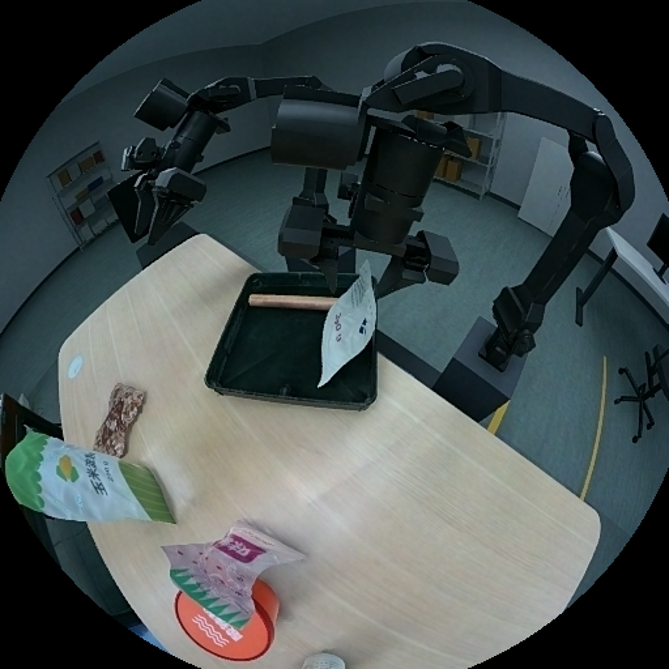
What distance is the wooden rolling pin seen at column 254, row 298 from the camera at?
485 millimetres

Does point column 163, row 345 sit beyond the 1000 millimetres mark from the camera?
No

From where this photo was taken, how far away is point column 393, row 528?
258 millimetres

